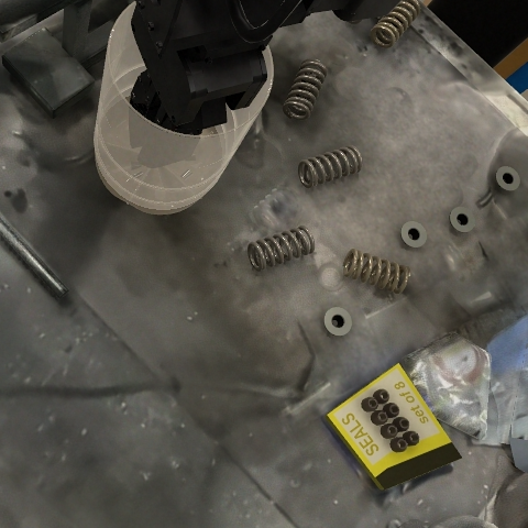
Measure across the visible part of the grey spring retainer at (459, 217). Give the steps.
Real size ≈ 2.5 cm
Edges: (452, 210), (471, 229)
Size in the image = sqrt((471 - 452)^2 + (229 - 210)^2) = 27 px
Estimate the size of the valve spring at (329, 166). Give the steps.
Real size ≈ 5.7 cm
Edges: (299, 176), (361, 156)
Size in the image = sqrt((361 - 299)^2 + (176 - 156)^2) = 65 px
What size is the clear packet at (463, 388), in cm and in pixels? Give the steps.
Real size ≈ 7.8 cm
Edges: (432, 341), (486, 421)
Size in the image = sqrt((486 - 432)^2 + (421 - 341)^2) = 97 px
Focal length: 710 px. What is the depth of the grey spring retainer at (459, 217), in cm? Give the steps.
Distance = focal length * real size / size in the image = 710 * 2.5 / 27 = 65.7 cm
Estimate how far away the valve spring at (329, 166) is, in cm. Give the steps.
Distance = focal length * real size / size in the image = 710 * 5.7 / 65 = 62.3 cm
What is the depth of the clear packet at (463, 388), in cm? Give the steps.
Distance = focal length * real size / size in the image = 710 * 7.8 / 97 = 57.1 cm
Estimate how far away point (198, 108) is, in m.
0.437
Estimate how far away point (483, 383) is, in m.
0.604
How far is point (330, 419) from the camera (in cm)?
58.1
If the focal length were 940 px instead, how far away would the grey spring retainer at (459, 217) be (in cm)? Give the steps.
Distance = focal length * real size / size in the image = 940 * 2.5 / 27 = 87.0 cm
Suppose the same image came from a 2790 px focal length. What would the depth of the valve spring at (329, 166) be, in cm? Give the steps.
Distance = focal length * real size / size in the image = 2790 * 5.7 / 65 = 244.7 cm
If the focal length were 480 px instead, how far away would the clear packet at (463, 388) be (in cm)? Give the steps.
Distance = focal length * real size / size in the image = 480 * 7.8 / 97 = 38.6 cm
